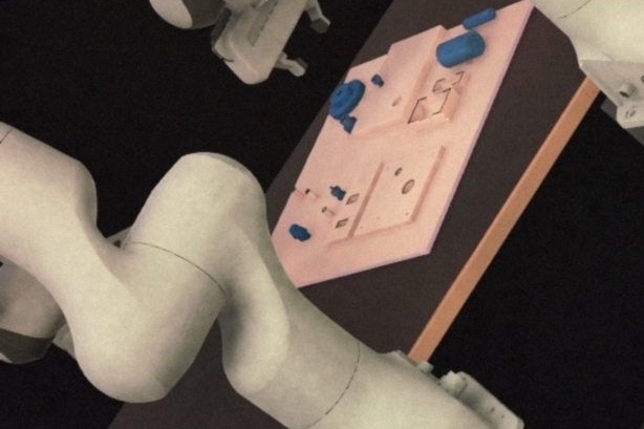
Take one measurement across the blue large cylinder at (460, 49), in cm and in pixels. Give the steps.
Physical size ~ 6.5 cm
Opposite edges: (437, 59), (483, 40)
Size in the image = sqrt((483 - 437)**2 + (59 - 40)**2) = 50 px
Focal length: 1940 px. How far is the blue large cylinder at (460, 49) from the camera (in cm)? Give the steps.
Distance from the camera = focal length * physical size / size in the image = 1940 * 6.5 / 50 = 252.2 cm
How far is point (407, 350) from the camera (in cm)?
211.4
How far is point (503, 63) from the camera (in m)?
2.339
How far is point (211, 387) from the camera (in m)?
2.427
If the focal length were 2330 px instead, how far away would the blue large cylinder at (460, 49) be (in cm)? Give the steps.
Distance from the camera = focal length * physical size / size in the image = 2330 * 6.5 / 50 = 302.9 cm
